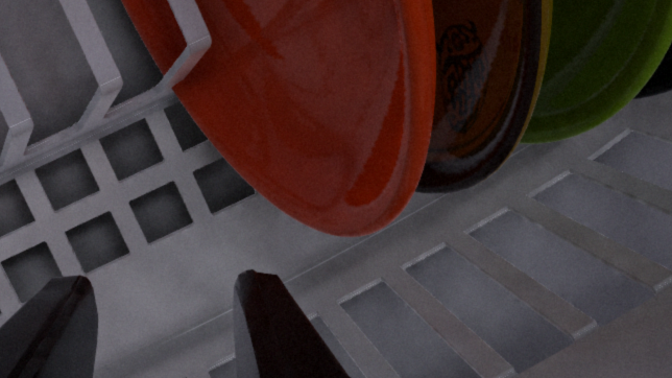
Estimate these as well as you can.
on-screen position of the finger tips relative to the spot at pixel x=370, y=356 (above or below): above
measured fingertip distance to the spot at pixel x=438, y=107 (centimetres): 12.4
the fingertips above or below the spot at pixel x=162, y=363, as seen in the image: above
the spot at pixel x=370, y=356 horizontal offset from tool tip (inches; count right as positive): 1.8
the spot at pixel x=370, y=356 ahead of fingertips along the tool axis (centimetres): 5.3
